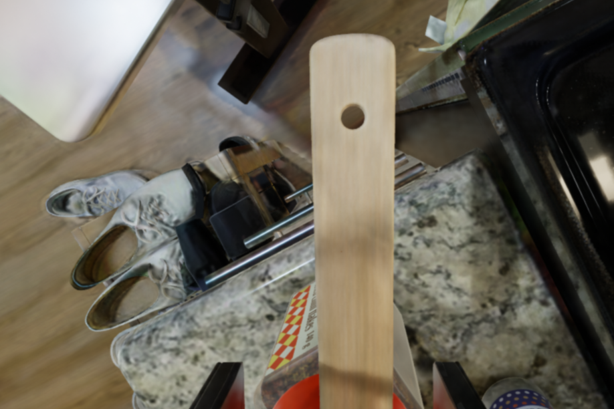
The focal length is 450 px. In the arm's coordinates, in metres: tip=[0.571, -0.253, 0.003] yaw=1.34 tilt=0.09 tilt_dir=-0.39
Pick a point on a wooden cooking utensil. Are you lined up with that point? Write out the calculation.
Wooden cooking utensil: at (362, 197)
Where the gripper would land: (339, 367)
Error right in the picture ≈ 0.006 m
Error up in the picture ≈ 0.053 m
Picture right, in the arm's axes = (cos(yaw), sin(yaw)) = (cos(1.34), sin(1.34)) = (0.229, 0.973)
Picture up, in the arm's axes = (-sin(yaw), cos(yaw)) = (-0.973, 0.229)
Move = error right × picture right + error up × picture up = 0.006 × (0.229, 0.973) + 0.053 × (-0.973, 0.229) = (-0.050, 0.018) m
Target = tip + move = (0.571, -0.253) + (-0.050, 0.018) = (0.521, -0.235) m
Length of the move = √((-0.050)² + 0.018²) = 0.053 m
Lined up (within 0.02 m)? 0.053 ≥ 0.02, so no
